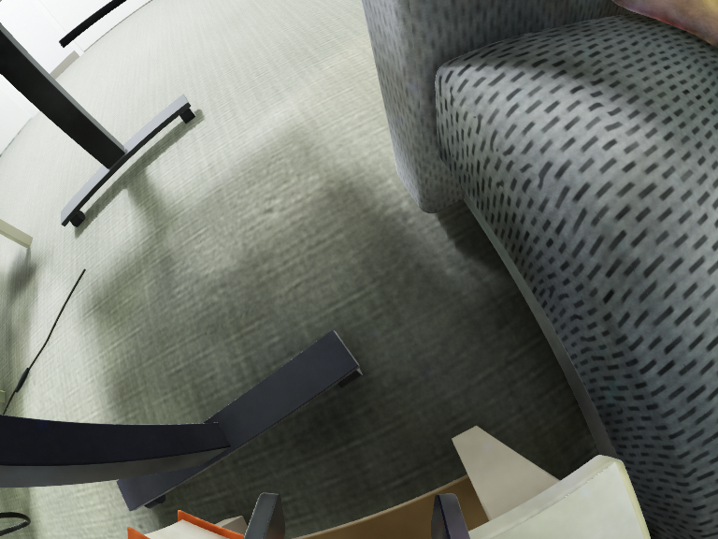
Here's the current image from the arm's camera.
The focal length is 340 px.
Sideways, where's the spot at (603, 127) compared to the fingertips (centimeters)?
=> 17 centimetres to the right
How far is the spot at (171, 428) displaced sideways from the gripper fingers (centimeters)?
=> 27 centimetres to the left
the depth at the spot at (171, 428) (centimeters)?
=> 41 centimetres
I need to point straight at the spot at (645, 121). How much left/right, how much up/down (centimeters)?
=> 21 centimetres to the right, 19 centimetres up
Teleop check: in the wrist view, should I jog up or down to line up with the spot at (603, 127), and how far (centimeters)?
=> 18 centimetres up
From the tips of the fingers, how far forward along the approach axis is the spot at (603, 127) (centimeters)?
=> 10 centimetres
How far forward must the end effector still travel before its fingertips come level with the spot at (645, 121) (centimeters)?
=> 8 centimetres
